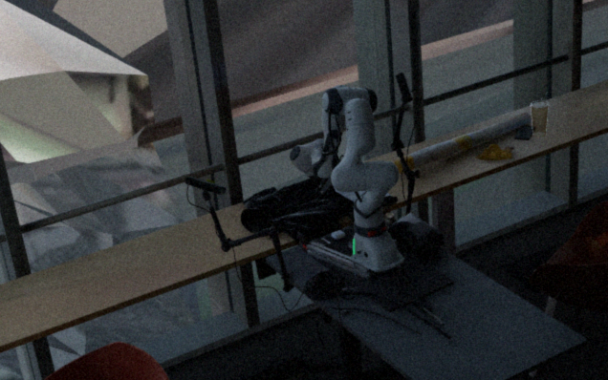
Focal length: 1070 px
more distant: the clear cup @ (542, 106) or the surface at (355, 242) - the clear cup @ (542, 106)
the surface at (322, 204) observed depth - 15.5 ft
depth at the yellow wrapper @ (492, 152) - 16.4 ft
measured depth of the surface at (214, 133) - 15.8 ft
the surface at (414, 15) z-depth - 16.5 ft
